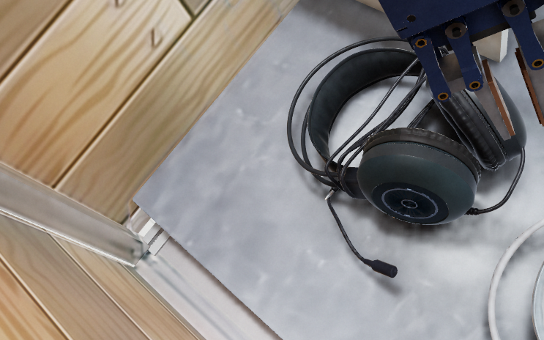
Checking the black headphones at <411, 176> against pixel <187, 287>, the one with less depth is the black headphones at <411, 176>.
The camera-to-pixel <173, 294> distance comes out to twenty-six inches.
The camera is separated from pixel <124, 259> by twenty-seven inches.
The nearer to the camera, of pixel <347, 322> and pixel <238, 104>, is pixel <347, 322>.
